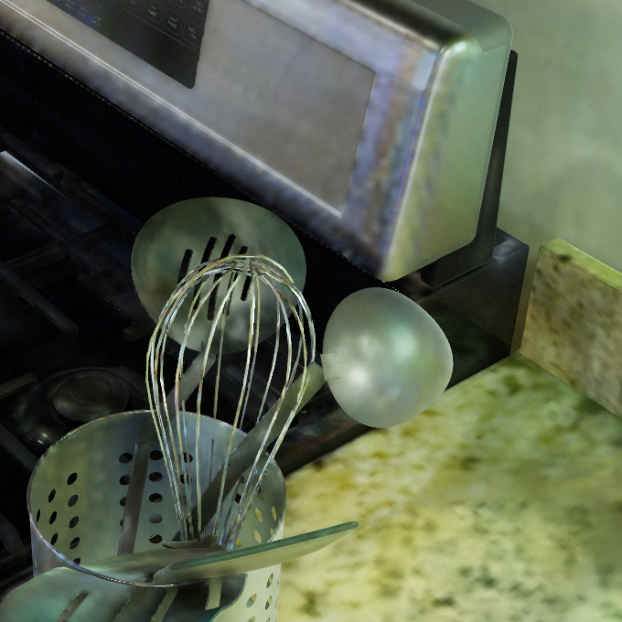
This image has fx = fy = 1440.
depth of the metal whisk at [176, 496]
I need it in centimetres. Roughly is fine. Tell me briefly. -> Its depth is about 70 centimetres.
For the spot at pixel [111, 58] and the slotted spatula at [25, 612], whose distance to the camera is larger? Tell me briefly. -> That's the spot at pixel [111, 58].
how much deeper in the frame is the burner cap at [69, 400] than the metal ladle at [377, 328]
I need it in centimetres. Roughly is fine. Tell me briefly. -> 31 centimetres farther.
Find the distance between the spot at pixel [112, 30] and the camera. I need it in centimetres. Roughly is fine. Tell me briefly. -> 109 centimetres, roughly.
Is the spot at pixel [549, 406] nearer the camera than the spot at pixel [613, 615] is? Answer yes or no. -> No.
Using depth, how far is the burner cap at [69, 400] from the slotted spatula at [25, 612]? I need it in centimetres. Roughly is fine. Tell me briefly. -> approx 44 centimetres
Which one is more distant from the lens: the spot at pixel [596, 211] or the spot at pixel [325, 530]? Tell me briefly. -> The spot at pixel [596, 211] lies farther out.
